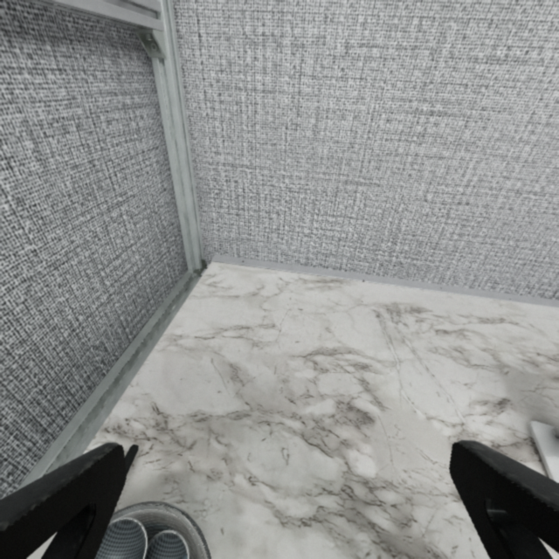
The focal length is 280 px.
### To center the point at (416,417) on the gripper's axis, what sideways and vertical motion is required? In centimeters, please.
right by 16.1 centimeters, down by 16.0 centimeters

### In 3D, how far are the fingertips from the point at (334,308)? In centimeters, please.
41.2 centimeters

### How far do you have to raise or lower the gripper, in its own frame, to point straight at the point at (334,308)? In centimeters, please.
down by 7.6 centimeters

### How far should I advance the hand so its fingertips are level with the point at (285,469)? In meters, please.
0.168 meters

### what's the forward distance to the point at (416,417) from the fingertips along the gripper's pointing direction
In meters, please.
0.223 meters

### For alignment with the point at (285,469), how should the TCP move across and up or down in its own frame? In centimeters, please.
right by 0.2 centimeters, down by 17.7 centimeters

